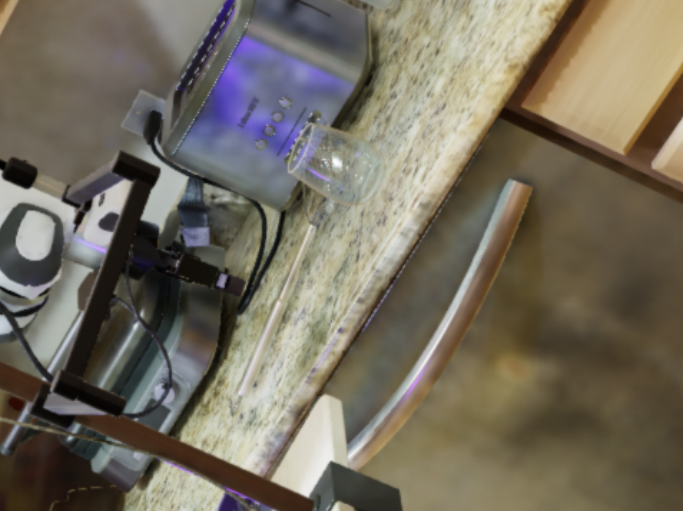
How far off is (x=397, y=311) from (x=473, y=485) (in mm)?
281

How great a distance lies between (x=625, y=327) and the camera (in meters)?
3.078

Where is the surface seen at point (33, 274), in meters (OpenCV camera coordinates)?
(-0.370, 0.022, 3.094)

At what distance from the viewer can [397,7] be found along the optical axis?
340.3 cm

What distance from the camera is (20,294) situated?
10.222 feet

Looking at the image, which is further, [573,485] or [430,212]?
[573,485]

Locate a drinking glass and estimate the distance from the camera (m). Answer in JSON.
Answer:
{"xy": [358, 171], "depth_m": 3.083}

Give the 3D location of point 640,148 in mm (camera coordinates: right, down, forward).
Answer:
(344, -123, 2960)

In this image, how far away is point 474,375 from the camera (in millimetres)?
3116

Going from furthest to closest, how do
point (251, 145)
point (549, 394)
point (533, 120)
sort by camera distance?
1. point (251, 145)
2. point (549, 394)
3. point (533, 120)

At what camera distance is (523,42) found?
2837 mm

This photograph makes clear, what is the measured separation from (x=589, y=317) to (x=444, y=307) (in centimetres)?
17.3

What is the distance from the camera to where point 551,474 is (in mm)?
3198

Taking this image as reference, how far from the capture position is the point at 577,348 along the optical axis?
3095 mm

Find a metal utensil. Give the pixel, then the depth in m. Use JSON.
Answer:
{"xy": [267, 341], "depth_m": 3.268}

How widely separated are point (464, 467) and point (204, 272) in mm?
403

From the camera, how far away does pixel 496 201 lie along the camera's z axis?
2.985 m

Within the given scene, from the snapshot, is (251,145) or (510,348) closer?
(510,348)

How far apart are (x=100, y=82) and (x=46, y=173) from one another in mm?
172
